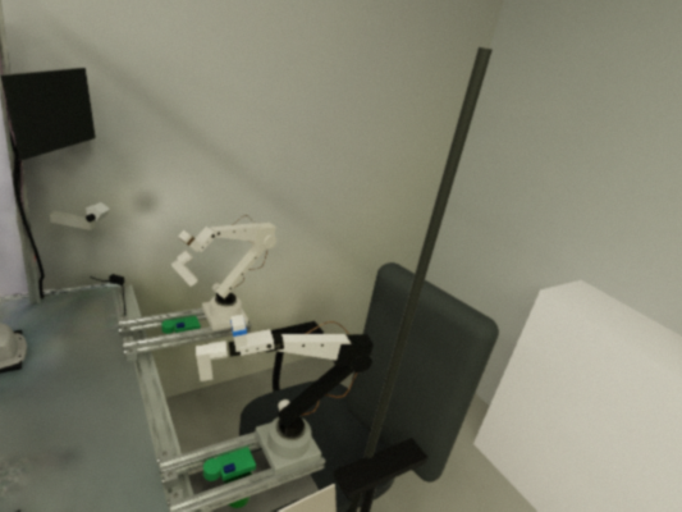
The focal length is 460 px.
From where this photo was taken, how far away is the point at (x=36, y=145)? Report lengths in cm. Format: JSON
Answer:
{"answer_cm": 118.4}
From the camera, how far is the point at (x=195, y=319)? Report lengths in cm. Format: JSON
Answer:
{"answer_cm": 149.7}
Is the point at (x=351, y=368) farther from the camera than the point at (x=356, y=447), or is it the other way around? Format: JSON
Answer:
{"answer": "point at (x=356, y=447)"}
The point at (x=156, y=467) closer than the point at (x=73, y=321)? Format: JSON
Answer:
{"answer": true}
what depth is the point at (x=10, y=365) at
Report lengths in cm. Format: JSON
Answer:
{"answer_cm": 119.7}
